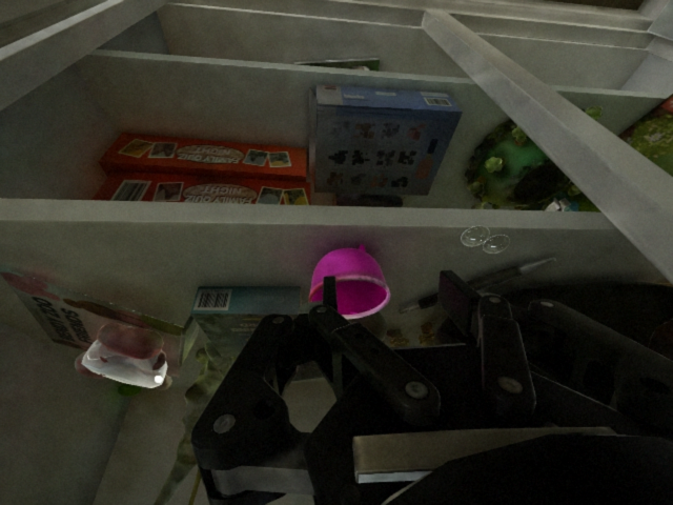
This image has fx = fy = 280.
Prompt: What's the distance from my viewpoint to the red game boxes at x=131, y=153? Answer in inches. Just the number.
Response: 15.1

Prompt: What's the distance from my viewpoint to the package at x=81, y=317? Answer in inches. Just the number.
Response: 9.5

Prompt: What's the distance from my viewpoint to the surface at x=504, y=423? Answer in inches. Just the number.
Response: 2.7

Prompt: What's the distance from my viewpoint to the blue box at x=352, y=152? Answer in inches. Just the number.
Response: 15.4

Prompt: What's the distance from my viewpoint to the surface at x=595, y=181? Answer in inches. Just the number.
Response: 8.9

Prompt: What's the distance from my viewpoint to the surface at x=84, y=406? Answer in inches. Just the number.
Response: 14.2

